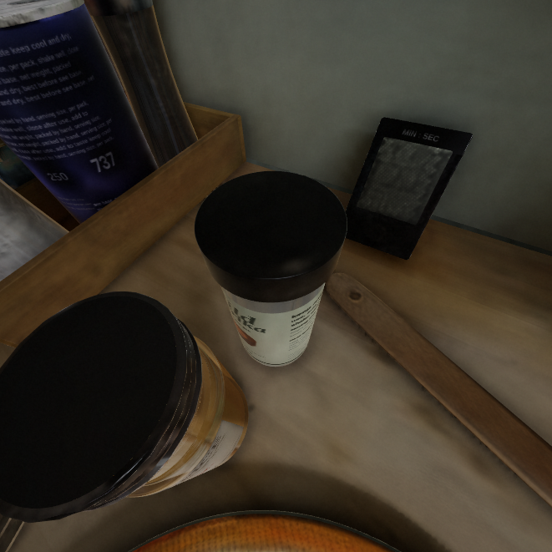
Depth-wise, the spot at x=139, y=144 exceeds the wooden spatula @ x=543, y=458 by 4.4 cm.
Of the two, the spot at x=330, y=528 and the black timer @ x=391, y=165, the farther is the black timer @ x=391, y=165.
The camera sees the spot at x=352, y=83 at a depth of 18.3 cm.
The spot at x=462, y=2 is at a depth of 13.1 cm.
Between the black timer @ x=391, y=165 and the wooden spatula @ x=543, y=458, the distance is 17.7 cm.
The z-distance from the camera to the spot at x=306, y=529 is 11.1 cm.
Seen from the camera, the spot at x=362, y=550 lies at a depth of 10.8 cm.
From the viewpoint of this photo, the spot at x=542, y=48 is 13.3 cm away.
